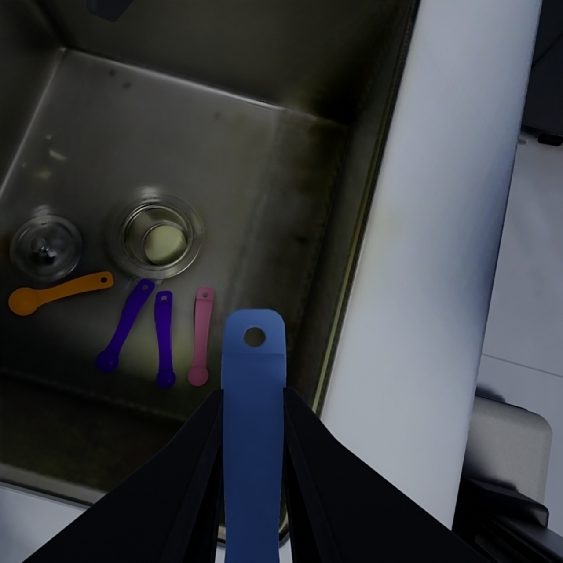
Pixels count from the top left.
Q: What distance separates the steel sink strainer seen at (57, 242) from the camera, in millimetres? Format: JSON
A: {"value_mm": 435}
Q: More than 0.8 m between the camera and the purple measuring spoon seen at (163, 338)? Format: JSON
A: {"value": false}
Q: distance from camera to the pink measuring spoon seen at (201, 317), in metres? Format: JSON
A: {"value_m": 0.426}
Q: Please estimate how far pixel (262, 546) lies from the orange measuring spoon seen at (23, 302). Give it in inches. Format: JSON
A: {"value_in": 16.3}
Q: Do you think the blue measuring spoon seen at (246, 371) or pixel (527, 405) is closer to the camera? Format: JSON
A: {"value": "blue measuring spoon seen at (246, 371)"}
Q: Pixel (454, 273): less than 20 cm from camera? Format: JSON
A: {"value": false}
